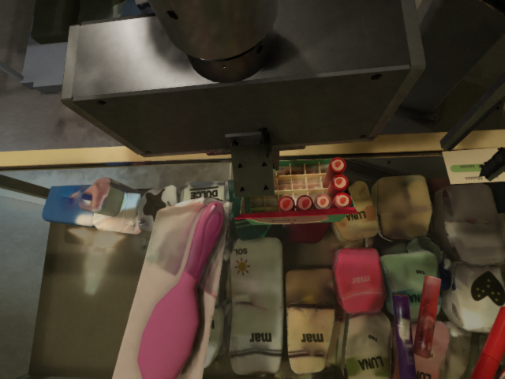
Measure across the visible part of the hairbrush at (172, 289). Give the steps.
Actual span ≈ 10.6 cm
Endpoints: (138, 283), (216, 297)
Span in the image = √((216 - 138)² + (297 - 283)²) = 79 px
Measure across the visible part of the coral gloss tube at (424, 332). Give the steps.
Actual span ≈ 5.6 cm
Endpoints: (421, 356), (428, 304)
Span in the image = √((428 - 421)² + (356 - 304)²) = 52 px
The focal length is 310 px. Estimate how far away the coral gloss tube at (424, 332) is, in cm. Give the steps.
Depth = focal length × actual span / span in the image = 310 × 5.6 / 52 = 33.4 cm
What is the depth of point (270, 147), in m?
0.192
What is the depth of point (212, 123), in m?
0.172
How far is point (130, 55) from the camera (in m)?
0.145
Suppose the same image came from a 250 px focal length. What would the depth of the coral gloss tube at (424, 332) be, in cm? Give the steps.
Depth = focal length × actual span / span in the image = 250 × 5.6 / 52 = 26.9 cm
